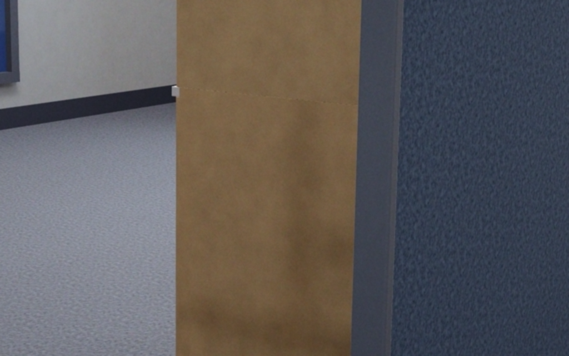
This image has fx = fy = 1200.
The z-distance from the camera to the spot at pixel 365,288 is 133cm.
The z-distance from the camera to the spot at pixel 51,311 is 297cm.
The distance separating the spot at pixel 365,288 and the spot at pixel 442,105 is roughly 23cm.
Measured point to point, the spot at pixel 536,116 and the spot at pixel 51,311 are 167cm apart.
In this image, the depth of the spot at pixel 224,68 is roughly 214cm.
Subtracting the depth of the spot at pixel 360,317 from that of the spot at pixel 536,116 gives 30cm.
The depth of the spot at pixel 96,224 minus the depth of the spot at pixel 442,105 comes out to 250cm.
